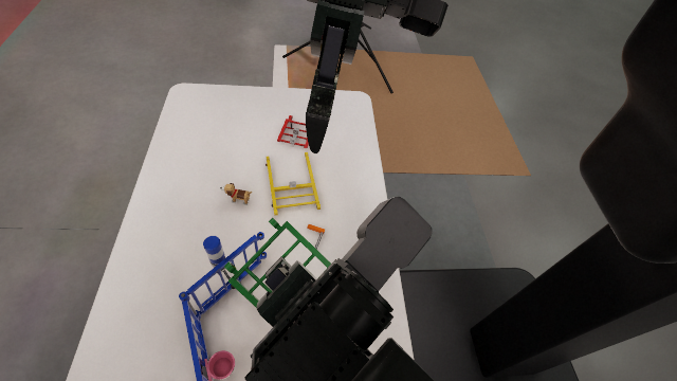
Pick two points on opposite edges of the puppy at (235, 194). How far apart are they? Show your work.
Physical size ≈ 7.1 cm
Opposite edges: (220, 187), (249, 201)
Size in the image = sqrt((249 - 220)^2 + (201 - 187)^2) = 32 px
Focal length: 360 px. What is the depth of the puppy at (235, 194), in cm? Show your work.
Depth = focal length * physical size / size in the image = 360 * 7.1 / 32 = 79.9 cm
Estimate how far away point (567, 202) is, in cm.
198.1
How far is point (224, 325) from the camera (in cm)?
67.8
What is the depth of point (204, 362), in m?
0.608
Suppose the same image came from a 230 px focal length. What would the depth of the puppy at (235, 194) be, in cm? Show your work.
Depth = focal length * physical size / size in the image = 230 * 7.1 / 32 = 51.0 cm
